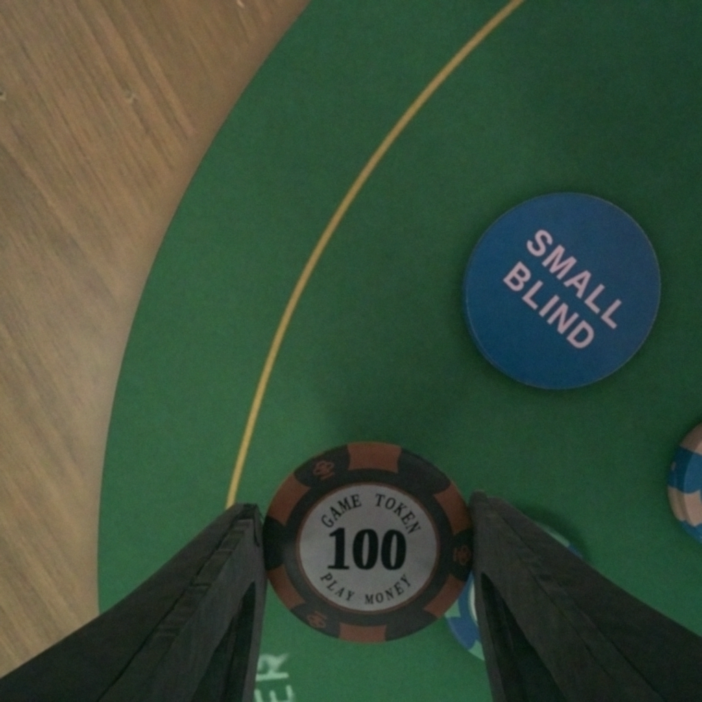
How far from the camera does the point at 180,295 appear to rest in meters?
0.126

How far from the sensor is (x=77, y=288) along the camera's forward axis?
0.422 feet

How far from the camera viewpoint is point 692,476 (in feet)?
0.401

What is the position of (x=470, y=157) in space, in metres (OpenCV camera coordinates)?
(0.030, -0.048, 0.121)

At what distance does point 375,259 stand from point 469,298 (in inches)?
1.01

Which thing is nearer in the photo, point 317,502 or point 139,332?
point 317,502

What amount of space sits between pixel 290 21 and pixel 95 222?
0.234ft

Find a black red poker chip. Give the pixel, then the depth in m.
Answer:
[395,567], 0.089 m

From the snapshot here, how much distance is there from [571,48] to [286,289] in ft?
0.300

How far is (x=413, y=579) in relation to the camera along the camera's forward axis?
0.090 m

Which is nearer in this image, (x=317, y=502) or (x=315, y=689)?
(x=317, y=502)

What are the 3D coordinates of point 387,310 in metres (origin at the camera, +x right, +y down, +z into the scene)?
(0.010, -0.010, 0.125)

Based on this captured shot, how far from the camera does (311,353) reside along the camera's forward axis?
12.7 centimetres

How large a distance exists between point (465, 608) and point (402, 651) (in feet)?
0.081

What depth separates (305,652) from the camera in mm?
137

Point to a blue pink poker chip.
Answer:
(675, 471)

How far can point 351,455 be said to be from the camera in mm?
86

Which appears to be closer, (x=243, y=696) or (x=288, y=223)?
(x=243, y=696)

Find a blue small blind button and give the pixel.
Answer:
[597, 287]

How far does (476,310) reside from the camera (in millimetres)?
121
